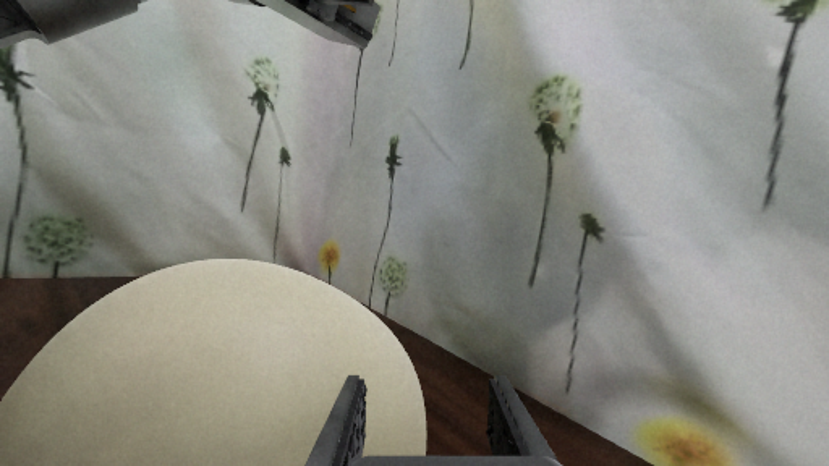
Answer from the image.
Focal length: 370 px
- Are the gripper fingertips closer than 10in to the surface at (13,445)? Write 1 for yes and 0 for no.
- 1
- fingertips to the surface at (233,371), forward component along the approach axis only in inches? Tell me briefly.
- About 0.9in.
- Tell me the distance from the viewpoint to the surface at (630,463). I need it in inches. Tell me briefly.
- The depth is 14.8in.
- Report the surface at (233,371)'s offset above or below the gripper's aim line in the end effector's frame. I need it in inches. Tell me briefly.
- A correction of 0.1in up.
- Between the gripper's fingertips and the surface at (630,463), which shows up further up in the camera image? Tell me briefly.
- The gripper's fingertips are further up in the camera image.
